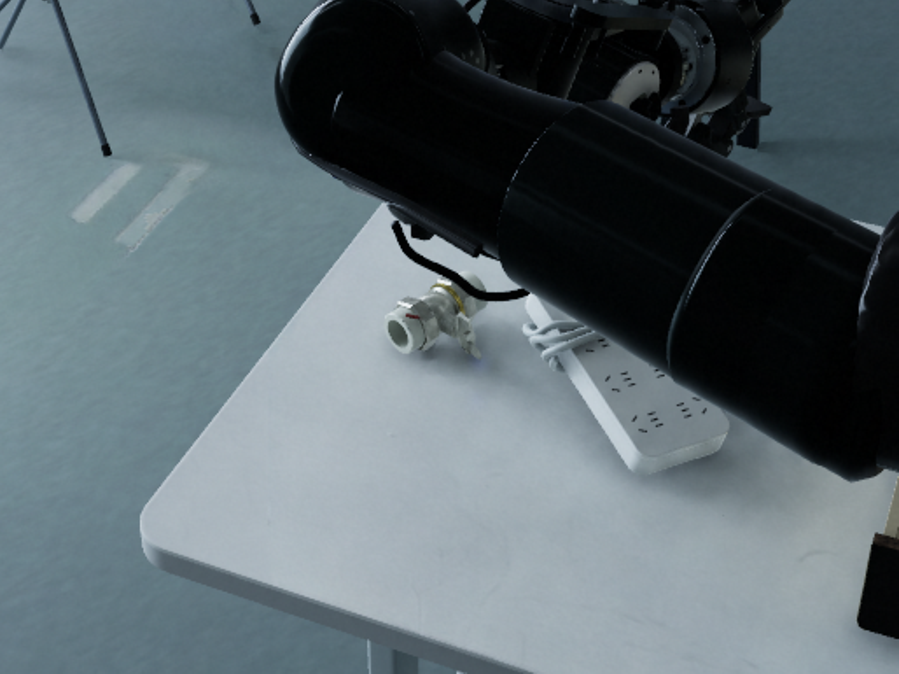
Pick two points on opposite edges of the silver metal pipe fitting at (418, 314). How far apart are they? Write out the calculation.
Real size ≈ 6.9 cm
Endpoints: (390, 312), (472, 319)
Apparent size = √((472 − 390)² + (319 − 312)²) = 82 px
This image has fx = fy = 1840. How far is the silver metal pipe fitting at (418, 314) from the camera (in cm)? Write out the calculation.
Distance from the camera = focal length × real size ÷ apparent size = 1840 × 6.9 ÷ 82 = 154.8 cm
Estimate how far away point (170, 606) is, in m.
2.30
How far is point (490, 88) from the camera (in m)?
0.81
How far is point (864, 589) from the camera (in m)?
1.23
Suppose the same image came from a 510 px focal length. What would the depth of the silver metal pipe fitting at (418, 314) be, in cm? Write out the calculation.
Distance from the camera = focal length × real size ÷ apparent size = 510 × 6.9 ÷ 82 = 42.9 cm
